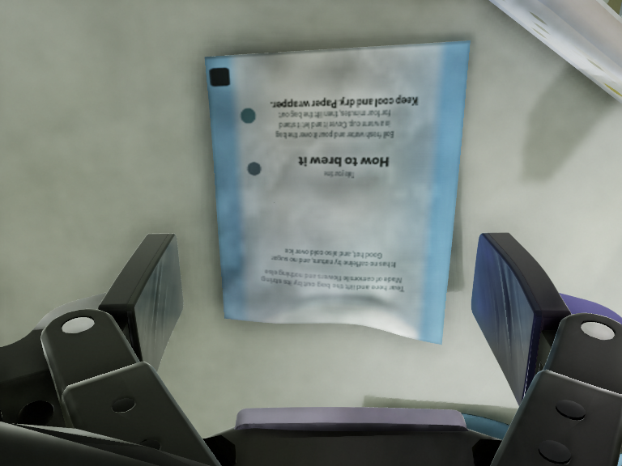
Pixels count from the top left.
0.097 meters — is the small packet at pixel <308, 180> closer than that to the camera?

No.

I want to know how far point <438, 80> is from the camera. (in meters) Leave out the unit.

0.144

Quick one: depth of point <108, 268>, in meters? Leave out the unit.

0.167

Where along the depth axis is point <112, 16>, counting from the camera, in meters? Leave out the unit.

0.139

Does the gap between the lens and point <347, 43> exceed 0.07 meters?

Yes.

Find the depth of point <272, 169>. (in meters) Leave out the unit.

0.150

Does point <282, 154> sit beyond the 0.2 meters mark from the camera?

No.

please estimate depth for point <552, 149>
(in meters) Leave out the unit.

0.153

